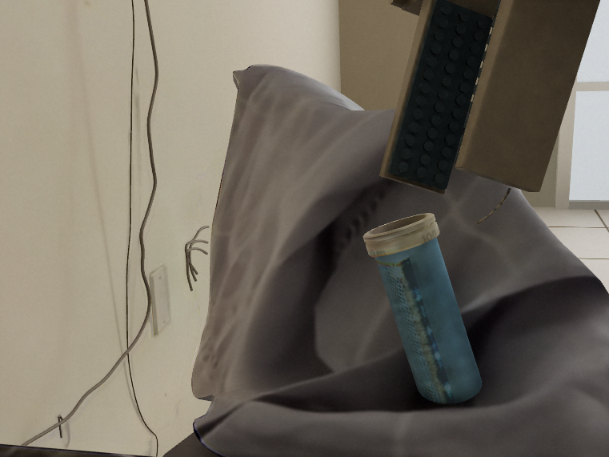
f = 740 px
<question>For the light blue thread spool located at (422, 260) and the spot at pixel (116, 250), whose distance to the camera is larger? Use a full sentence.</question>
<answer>As for the light blue thread spool located at (422, 260) and the spot at pixel (116, 250), the farther away is the spot at pixel (116, 250).</answer>
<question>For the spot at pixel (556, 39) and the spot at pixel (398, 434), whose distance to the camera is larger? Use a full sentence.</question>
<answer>As for the spot at pixel (556, 39) and the spot at pixel (398, 434), the farther away is the spot at pixel (398, 434).</answer>
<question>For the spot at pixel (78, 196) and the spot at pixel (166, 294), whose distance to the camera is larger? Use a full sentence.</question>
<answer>As for the spot at pixel (78, 196) and the spot at pixel (166, 294), the farther away is the spot at pixel (166, 294).</answer>
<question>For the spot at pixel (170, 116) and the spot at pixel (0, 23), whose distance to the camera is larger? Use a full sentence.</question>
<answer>As for the spot at pixel (170, 116) and the spot at pixel (0, 23), the farther away is the spot at pixel (170, 116).</answer>
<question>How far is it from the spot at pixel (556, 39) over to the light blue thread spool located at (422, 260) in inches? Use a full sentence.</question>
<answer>Between the spot at pixel (556, 39) and the light blue thread spool located at (422, 260), the distance is 2.5 inches.</answer>
